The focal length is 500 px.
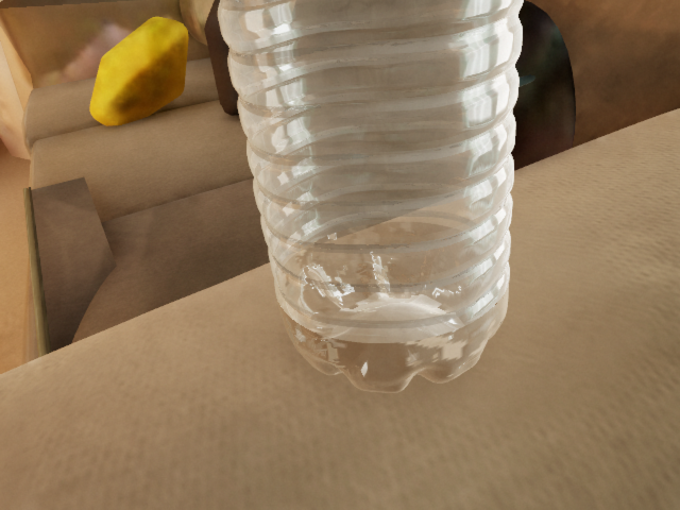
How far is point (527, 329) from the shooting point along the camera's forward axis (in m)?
0.150

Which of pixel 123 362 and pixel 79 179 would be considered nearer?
pixel 123 362

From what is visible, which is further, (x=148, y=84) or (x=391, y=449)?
(x=148, y=84)

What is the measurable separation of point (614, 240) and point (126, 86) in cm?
114.5

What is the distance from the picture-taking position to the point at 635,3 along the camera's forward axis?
1.456ft

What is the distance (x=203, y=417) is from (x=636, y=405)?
111 mm

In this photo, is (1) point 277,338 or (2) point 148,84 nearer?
(1) point 277,338

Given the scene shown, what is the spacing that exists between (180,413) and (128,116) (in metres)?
1.168

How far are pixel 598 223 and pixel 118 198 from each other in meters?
0.813

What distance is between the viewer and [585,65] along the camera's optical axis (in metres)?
0.488

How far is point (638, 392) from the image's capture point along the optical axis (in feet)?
0.425

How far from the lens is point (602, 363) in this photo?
0.448ft

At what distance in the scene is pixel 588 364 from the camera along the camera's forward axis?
137mm

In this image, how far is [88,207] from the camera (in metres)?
0.813

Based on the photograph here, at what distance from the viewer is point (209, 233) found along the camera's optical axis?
2.298 ft

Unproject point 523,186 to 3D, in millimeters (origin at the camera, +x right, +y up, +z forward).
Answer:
(86, 32, 234)

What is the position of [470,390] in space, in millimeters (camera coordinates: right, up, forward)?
(35, -36, 134)
